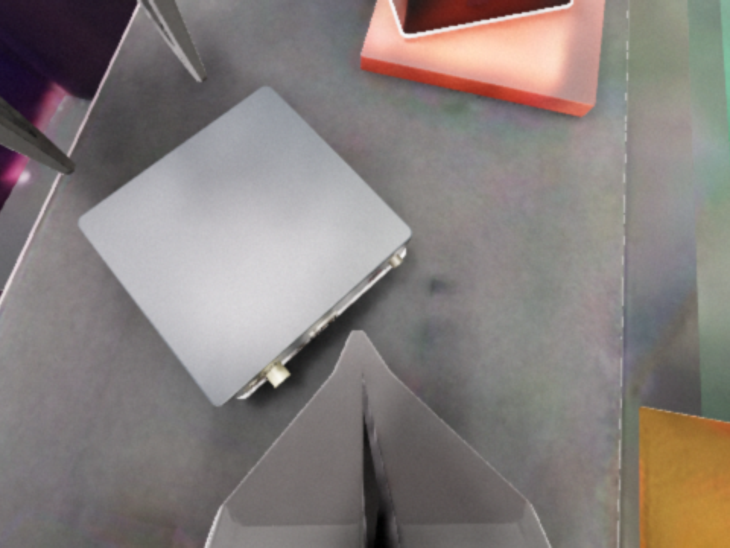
point (624, 385) distance from viewpoint (inches):
6.0
distance camera to the orange-red slab at (546, 72) (inches):
7.0
point (587, 87) z distance from camera (inches):
6.9
point (403, 177) z distance from camera (inches):
6.7
